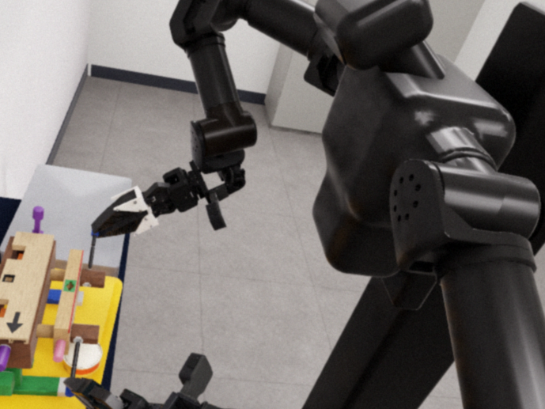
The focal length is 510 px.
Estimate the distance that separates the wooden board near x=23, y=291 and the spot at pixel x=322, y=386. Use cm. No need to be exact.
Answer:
72 centimeters
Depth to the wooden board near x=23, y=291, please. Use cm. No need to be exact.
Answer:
84 centimeters
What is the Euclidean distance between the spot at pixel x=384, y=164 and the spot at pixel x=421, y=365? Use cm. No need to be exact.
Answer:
52 centimeters
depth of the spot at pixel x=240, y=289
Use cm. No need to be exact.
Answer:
250 centimeters
